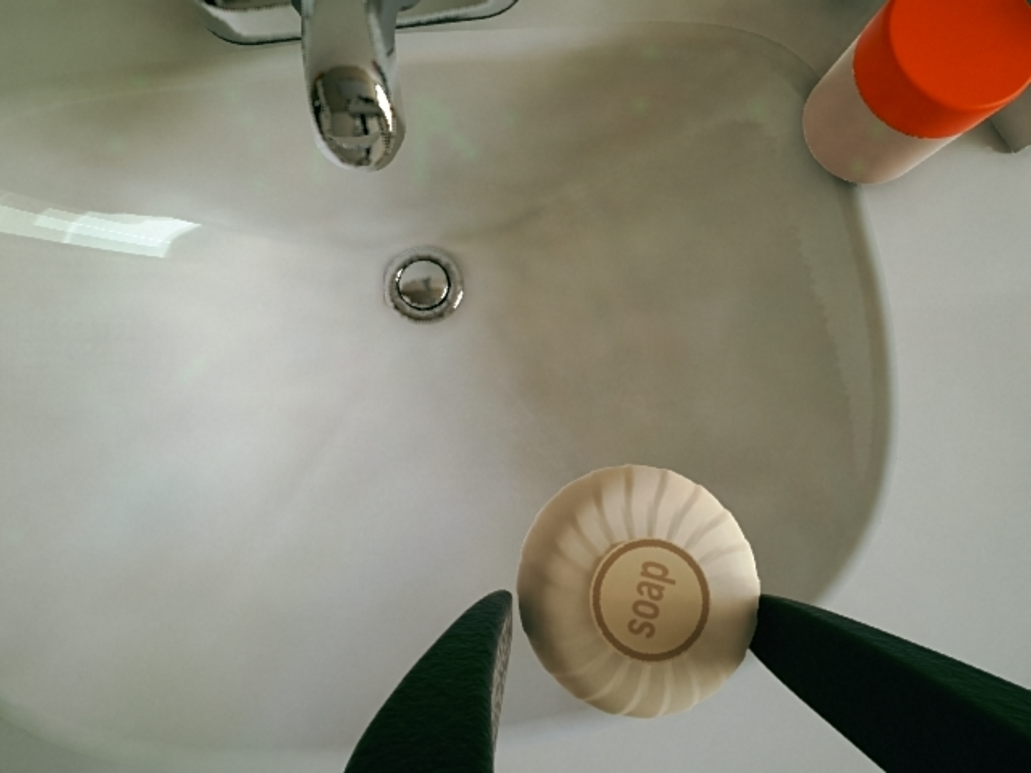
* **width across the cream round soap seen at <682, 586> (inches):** 2
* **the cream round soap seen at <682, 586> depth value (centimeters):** 13
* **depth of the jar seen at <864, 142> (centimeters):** 21
